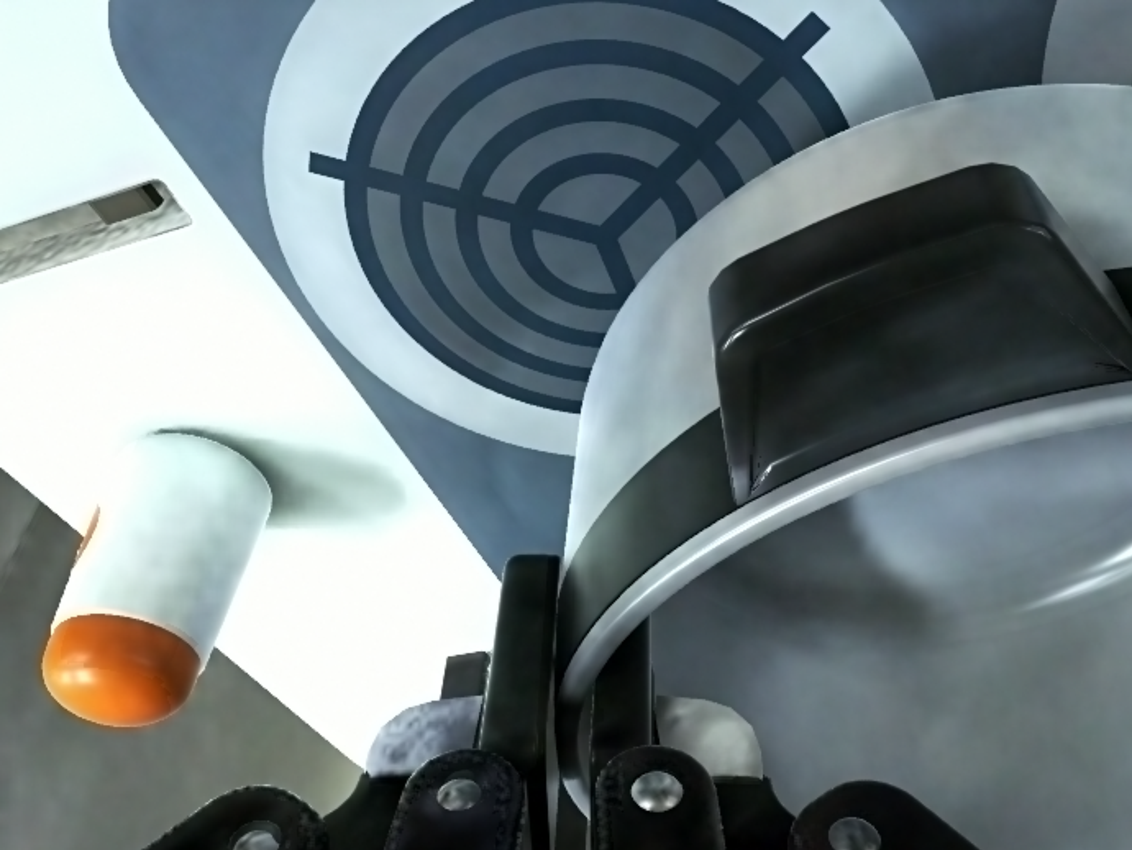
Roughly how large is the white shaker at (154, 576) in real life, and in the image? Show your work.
Physical size ≈ 6.1 cm
Edge pixels: (94, 721), (211, 441)
Size in pixels = sqrt((211 - 94)^2 + (721 - 441)^2) = 303 px
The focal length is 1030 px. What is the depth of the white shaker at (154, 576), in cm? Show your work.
Depth = focal length * physical size / size in pixels = 1030 * 6.1 / 303 = 20.7 cm
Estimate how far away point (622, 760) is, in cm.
10.2
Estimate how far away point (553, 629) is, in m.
0.12
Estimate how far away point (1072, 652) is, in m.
0.19
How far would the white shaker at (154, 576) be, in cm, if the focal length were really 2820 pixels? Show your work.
Depth = focal length * physical size / size in pixels = 2820 * 6.1 / 303 = 56.8 cm
